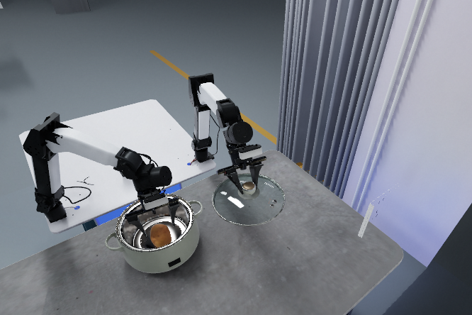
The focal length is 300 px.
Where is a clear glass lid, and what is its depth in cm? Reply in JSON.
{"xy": [263, 203], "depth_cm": 93.7}
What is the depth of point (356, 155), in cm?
200.5
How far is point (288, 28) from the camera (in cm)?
202.7
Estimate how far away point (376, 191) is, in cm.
198.6
